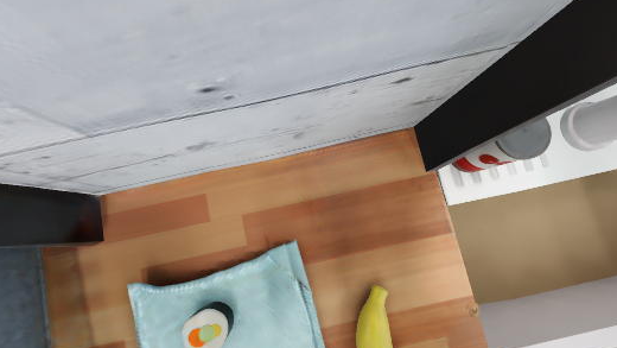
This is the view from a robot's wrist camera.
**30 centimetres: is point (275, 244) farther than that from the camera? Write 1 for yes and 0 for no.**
0

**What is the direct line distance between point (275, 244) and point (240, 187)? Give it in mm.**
66 millimetres

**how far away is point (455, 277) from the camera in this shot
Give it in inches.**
9.2 inches

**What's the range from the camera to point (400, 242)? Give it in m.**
0.237 metres

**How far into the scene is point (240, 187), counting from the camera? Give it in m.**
0.241 metres

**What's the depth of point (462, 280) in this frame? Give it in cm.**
23.3 centimetres

